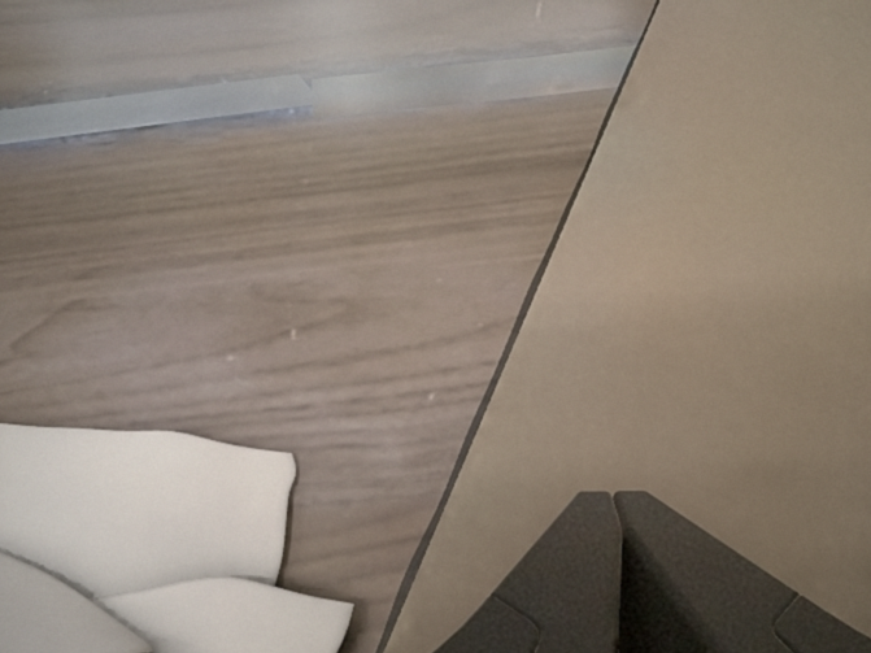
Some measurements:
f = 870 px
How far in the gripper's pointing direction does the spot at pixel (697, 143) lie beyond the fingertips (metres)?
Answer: 0.10
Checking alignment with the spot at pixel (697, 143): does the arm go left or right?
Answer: right
